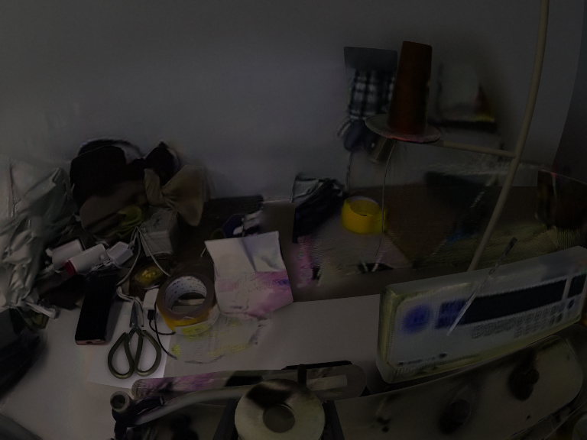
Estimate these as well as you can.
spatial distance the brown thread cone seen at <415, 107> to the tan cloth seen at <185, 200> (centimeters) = 56
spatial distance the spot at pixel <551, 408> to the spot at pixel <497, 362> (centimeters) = 8
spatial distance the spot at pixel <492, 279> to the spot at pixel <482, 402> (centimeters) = 10
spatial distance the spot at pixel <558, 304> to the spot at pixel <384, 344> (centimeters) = 18
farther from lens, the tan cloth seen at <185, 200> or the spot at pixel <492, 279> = tan cloth seen at <185, 200>
